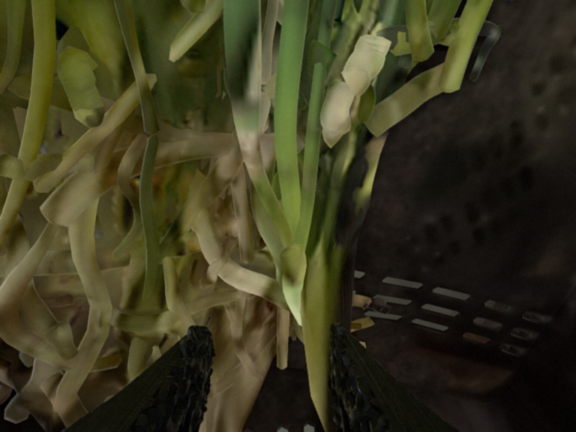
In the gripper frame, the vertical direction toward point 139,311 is down.
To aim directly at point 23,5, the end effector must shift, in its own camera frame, up.
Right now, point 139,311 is 9.1 centimetres from the gripper tips.
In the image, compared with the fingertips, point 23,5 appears higher.
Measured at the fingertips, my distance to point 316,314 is 6.2 centimetres.
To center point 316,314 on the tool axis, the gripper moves 2.0 centimetres to the right and 3.2 centimetres down.
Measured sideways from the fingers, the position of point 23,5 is 7.2 centimetres to the left.
